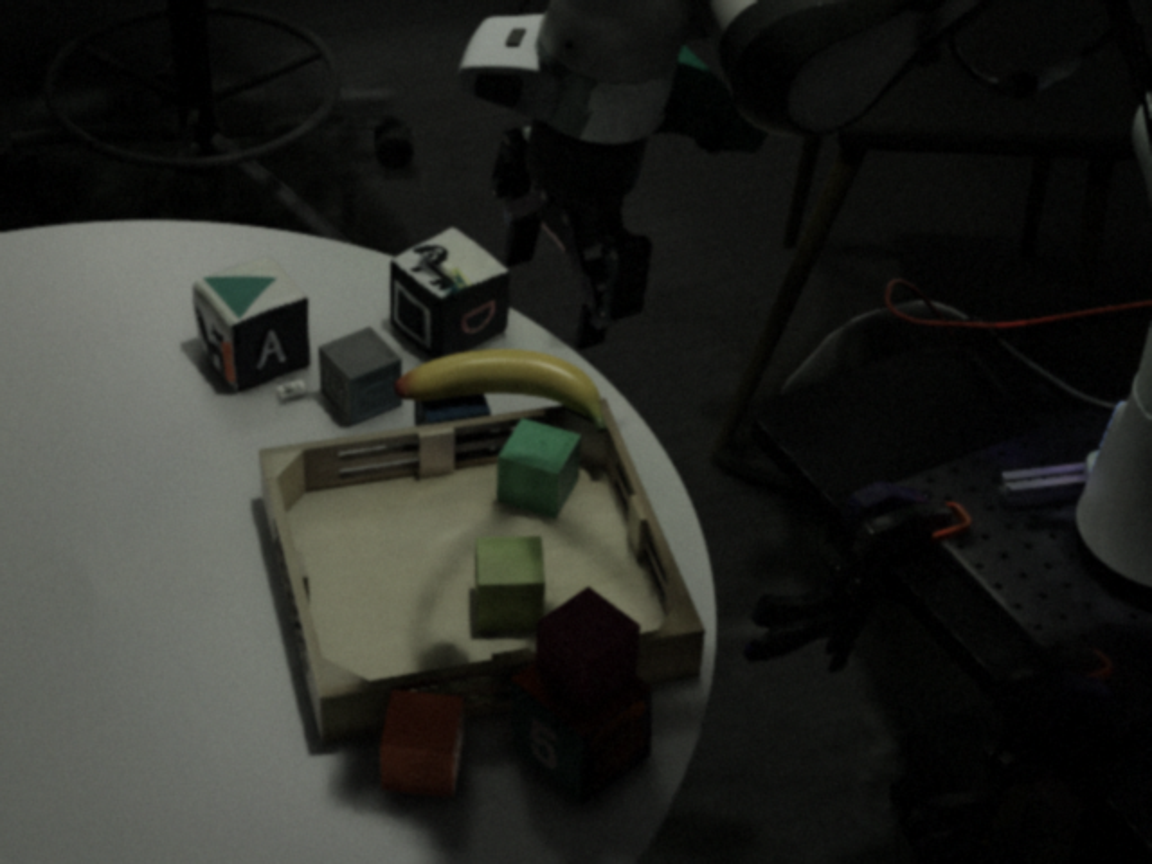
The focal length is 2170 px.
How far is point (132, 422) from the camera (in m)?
1.89
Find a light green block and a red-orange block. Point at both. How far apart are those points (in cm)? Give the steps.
Light green block: at (499, 594), depth: about 169.4 cm
Red-orange block: at (416, 764), depth: about 157.7 cm
Gap in the image plane: about 12.7 cm
Depth gap = 169.4 - 157.7 = 11.7 cm
Straight-line distance = sqrt(gap in the image plane^2 + depth gap^2) = sqrt(12.7^2 + 11.7^2) = 17.3 cm
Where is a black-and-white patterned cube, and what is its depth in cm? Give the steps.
Position in the image: (474, 297)
Opposite edges: (422, 243), (474, 347)
Apparent span = sqrt((474 - 422)^2 + (347 - 243)^2) = 116 px
True span: about 10.5 cm
Distance from the camera = focal length * true span / apparent span = 2170 * 10.5 / 116 = 196.4 cm
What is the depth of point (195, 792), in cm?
159.2
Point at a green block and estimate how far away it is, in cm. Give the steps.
Position in the image: (549, 456)
Opposite edges: (526, 509), (550, 426)
Apparent span = sqrt((550 - 526)^2 + (509 - 426)^2) = 86 px
True span: about 7.2 cm
Distance from the camera = focal length * true span / apparent span = 2170 * 7.2 / 86 = 181.7 cm
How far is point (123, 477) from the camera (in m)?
1.84
